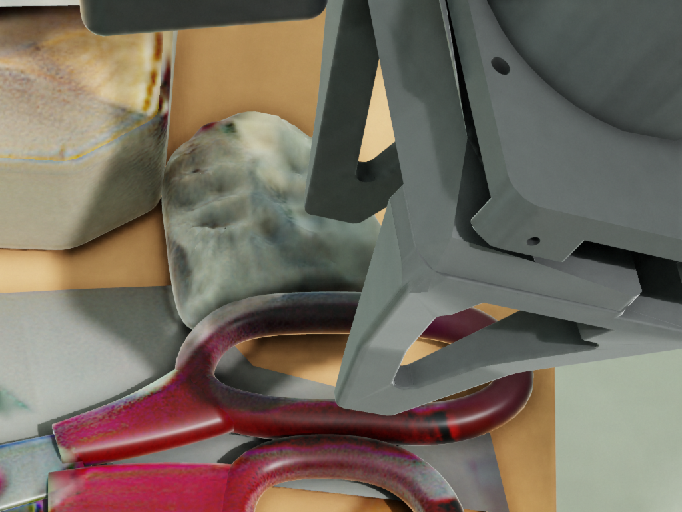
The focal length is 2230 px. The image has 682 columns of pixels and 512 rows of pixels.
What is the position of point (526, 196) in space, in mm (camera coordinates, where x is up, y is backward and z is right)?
(10, -380, 32)

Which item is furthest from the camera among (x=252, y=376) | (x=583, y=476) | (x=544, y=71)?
(x=583, y=476)

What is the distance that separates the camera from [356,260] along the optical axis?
0.570m

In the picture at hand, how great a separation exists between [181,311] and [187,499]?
0.187 ft

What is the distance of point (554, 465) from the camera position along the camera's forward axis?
54.8 centimetres

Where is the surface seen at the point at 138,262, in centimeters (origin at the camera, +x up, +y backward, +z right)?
(-0.2, -58.1, -5.3)

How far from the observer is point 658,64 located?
0.391m

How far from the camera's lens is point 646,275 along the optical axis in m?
0.431

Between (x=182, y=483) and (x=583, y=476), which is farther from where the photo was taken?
(x=583, y=476)

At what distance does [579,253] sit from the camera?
1.359 ft

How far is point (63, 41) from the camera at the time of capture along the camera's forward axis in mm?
573

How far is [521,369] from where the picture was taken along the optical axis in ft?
1.495

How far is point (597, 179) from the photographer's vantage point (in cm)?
39.2

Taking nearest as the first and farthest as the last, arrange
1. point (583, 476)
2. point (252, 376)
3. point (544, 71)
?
point (544, 71) < point (252, 376) < point (583, 476)

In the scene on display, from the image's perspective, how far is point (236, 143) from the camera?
0.586 meters

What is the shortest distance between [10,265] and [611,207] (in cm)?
23.2

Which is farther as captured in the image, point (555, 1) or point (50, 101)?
point (50, 101)

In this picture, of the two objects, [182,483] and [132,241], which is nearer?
[182,483]

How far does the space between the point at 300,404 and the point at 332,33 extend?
11.4 cm

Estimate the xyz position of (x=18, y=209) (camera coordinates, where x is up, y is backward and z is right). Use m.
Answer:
(0.012, -0.564, -0.081)

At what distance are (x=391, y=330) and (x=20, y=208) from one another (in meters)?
0.163

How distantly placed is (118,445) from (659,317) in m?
0.161
